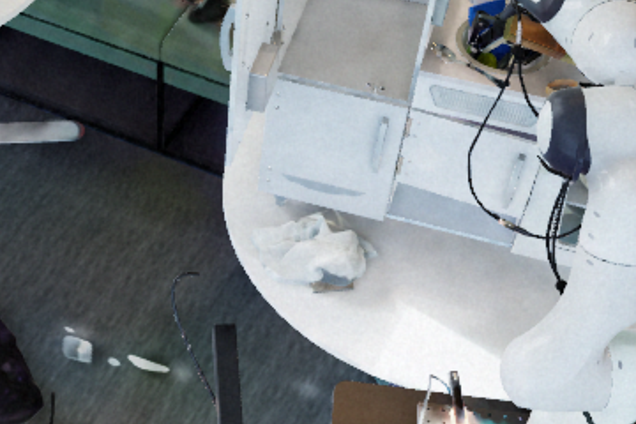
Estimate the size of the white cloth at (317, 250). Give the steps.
True size ~ 22.6 cm
Edge pixels: (260, 250), (376, 250)
Size in the image = 376 - 260 = 116 px
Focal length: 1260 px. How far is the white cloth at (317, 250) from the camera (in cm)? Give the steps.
Distance from the camera = focal length * true size / size in the image = 1260 * 22.6 / 116 = 245.5 cm
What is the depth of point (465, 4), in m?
2.233
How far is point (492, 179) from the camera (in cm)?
224.3
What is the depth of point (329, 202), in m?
2.444
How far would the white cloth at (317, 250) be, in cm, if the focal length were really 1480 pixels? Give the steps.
Distance from the camera = focal length * true size / size in the image = 1480 * 22.6 / 116 = 288.3 cm
